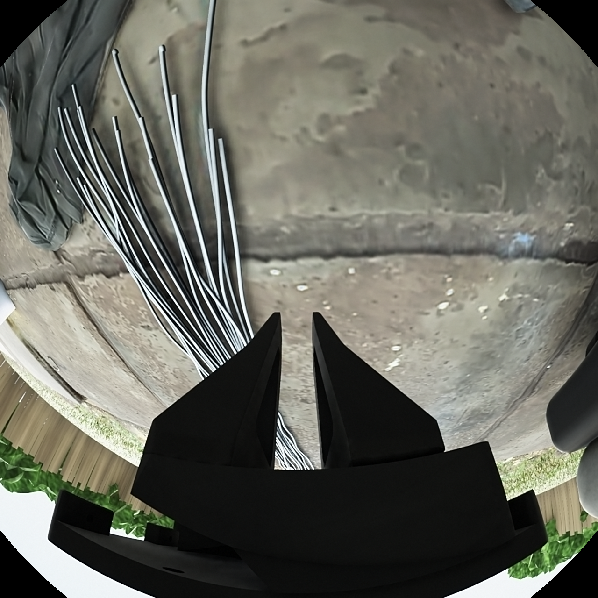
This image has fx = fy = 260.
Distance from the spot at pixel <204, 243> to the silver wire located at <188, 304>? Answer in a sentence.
The Euclidean distance from the silver wire located at <188, 304> to the spot at pixel <204, 243> measures 6.8cm.
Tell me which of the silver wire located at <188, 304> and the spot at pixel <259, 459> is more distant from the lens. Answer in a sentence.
Of the silver wire located at <188, 304> and the spot at pixel <259, 459>, the one sitting further away is the silver wire located at <188, 304>.
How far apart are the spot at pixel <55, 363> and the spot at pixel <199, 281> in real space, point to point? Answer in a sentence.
The estimated distance from the spot at pixel <199, 281> to the spot at pixel <55, 363> is 76.3cm.
